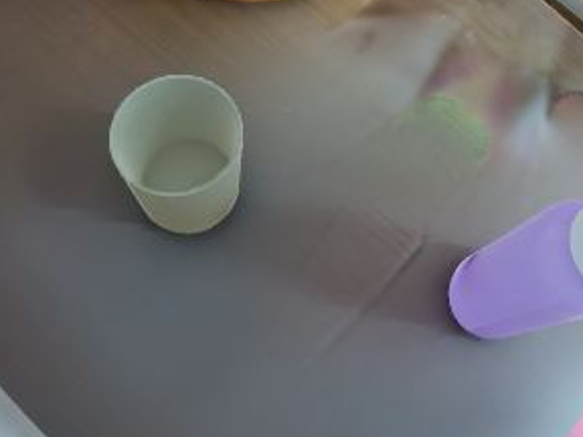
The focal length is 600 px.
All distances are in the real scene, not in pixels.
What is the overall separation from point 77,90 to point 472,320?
36.1 centimetres

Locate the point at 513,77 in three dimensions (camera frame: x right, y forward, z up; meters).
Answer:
(0.199, 0.504, 0.130)

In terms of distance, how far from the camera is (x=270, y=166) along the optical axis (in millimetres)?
460

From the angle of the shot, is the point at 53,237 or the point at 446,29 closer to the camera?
the point at 53,237

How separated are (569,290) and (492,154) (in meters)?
0.215

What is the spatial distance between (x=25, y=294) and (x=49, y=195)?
7.9 centimetres

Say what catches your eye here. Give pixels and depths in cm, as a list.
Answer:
- lilac water bottle [513,276]: 32.6 cm
- green tumbler [199,146]: 45.2 cm

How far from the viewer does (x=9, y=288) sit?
41.7 centimetres

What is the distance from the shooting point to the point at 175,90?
379 mm

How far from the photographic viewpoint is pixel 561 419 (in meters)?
0.421

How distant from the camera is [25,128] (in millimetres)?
455

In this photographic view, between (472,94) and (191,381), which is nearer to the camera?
(191,381)

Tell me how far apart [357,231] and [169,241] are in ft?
0.467

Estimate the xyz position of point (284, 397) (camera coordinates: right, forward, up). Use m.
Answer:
(-0.006, 0.412, -0.128)

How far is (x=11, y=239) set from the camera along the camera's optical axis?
1.404 feet

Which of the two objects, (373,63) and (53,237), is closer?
(53,237)

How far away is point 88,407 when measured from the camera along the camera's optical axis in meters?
0.398

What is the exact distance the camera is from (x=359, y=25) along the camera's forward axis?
50.5 centimetres
